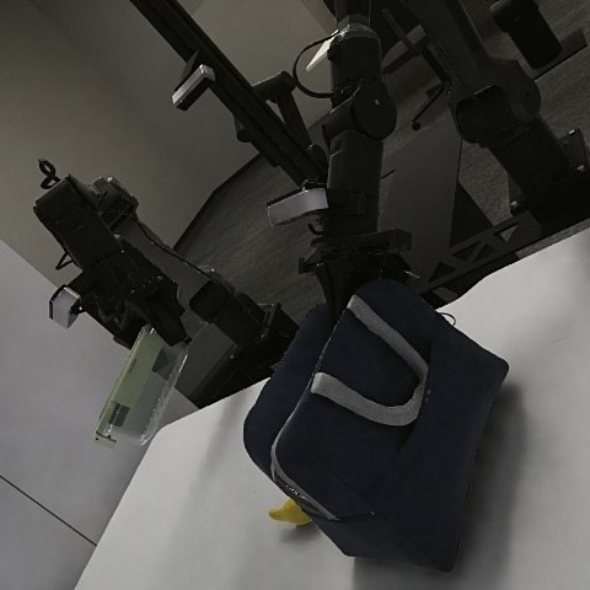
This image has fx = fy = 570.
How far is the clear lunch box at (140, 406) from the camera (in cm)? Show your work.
Physical size: about 11.7 cm
Endpoints: (124, 442), (169, 345)
Size in pixels = sqrt((169 - 124)^2 + (442 - 345)^2) = 107 px
Distance = focal length * physical size / size in pixels = 570 * 11.7 / 107 = 62.3 cm
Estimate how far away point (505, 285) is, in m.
0.739
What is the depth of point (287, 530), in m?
0.708
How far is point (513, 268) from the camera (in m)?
0.754
